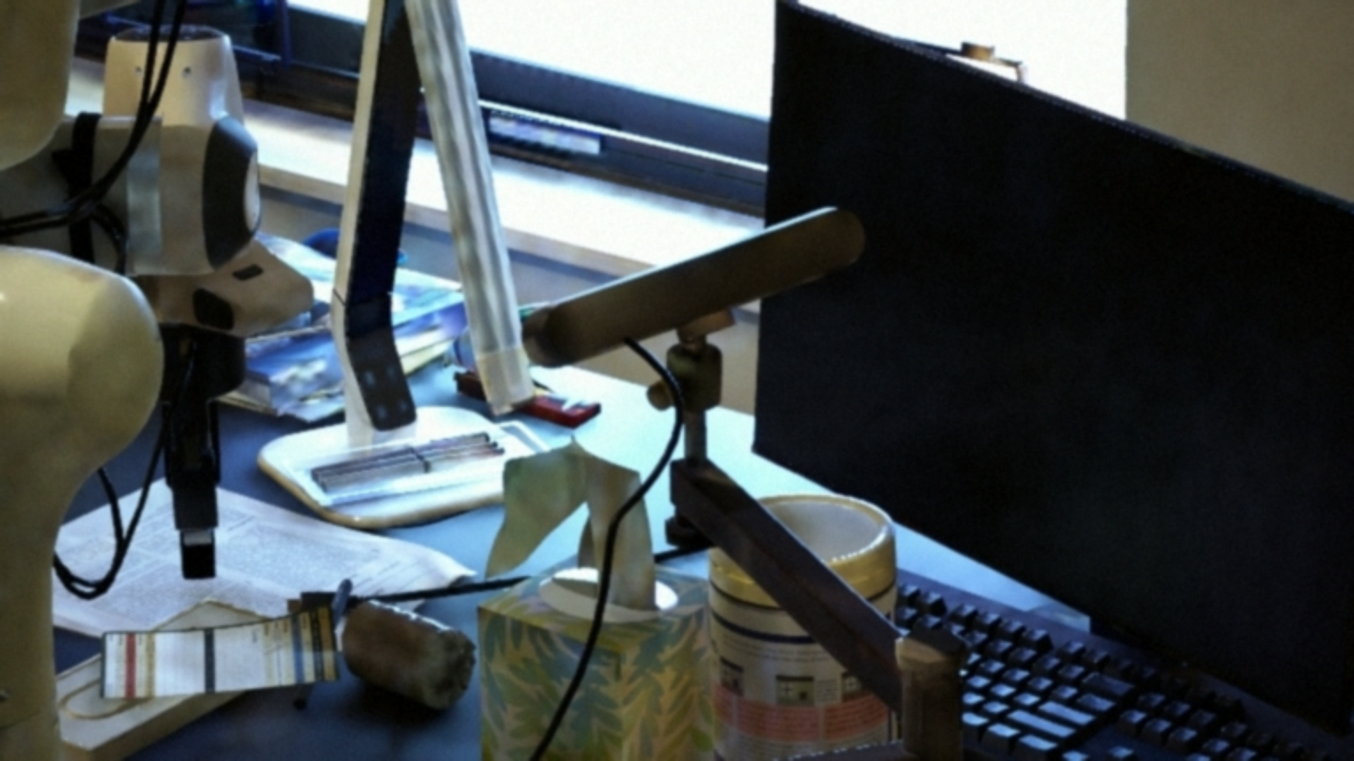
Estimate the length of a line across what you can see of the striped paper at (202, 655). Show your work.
Physical span ~ 15.0 cm
Edges: (100, 667), (336, 641)
Span in the image = sqrt((336 - 100)**2 + (667 - 641)**2) = 237 px
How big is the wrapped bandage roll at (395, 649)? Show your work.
Physical span ~ 8.6 cm
Edges: (344, 629), (470, 678)
Span in the image = sqrt((470 - 344)**2 + (678 - 629)**2) = 135 px
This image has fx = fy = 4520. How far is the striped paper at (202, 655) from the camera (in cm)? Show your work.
Depth = focal length * physical span / span in the image = 4520 * 15.0 / 237 = 286.1 cm
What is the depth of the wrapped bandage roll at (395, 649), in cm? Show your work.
Depth = focal length * physical span / span in the image = 4520 * 8.6 / 135 = 287.9 cm
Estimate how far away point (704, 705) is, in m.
2.685
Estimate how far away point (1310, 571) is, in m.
2.573
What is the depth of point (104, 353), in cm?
221.0
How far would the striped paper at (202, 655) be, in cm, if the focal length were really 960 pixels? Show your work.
Depth = focal length * physical span / span in the image = 960 * 15.0 / 237 = 60.8 cm
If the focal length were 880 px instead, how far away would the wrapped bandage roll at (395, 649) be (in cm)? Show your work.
Depth = focal length * physical span / span in the image = 880 * 8.6 / 135 = 56.1 cm
